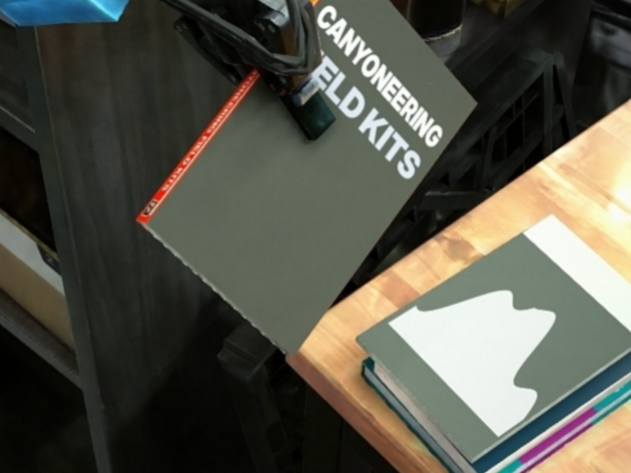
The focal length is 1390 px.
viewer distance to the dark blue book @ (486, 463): 1.12 m
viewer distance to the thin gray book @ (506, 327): 1.20 m
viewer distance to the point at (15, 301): 1.59 m
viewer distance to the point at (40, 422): 2.18 m
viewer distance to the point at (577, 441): 1.19 m
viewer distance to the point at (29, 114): 1.23 m
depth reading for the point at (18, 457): 2.14 m
